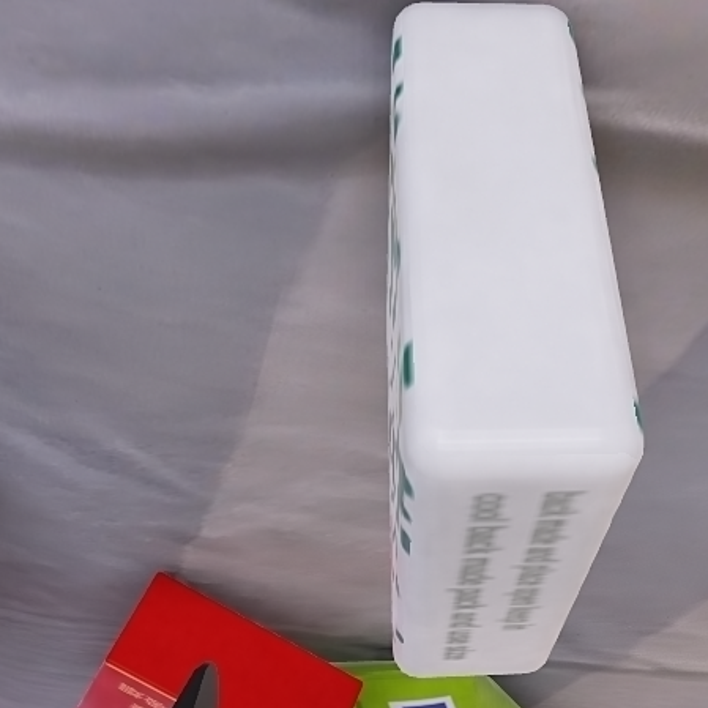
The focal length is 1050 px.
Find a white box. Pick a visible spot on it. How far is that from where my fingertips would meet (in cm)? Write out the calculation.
Where the fingertips would meet: at (506, 663), depth: about 9.8 cm
White box: at (525, 445), depth: about 7.5 cm
Ahead = object depth - fingertip depth = 7.5 - 9.8 = -2.3 cm
Right of the fingertips: about 0.0 cm
Down from the fingertips: about -2.4 cm
Distance = sqrt(ahead^2 + right^2 + down^2) = sqrt((-2.3)^2 + 0.0^2 + (-2.4)^2) = 3.3 cm
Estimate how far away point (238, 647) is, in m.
0.226
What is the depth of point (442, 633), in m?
0.104
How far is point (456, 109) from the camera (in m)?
0.093
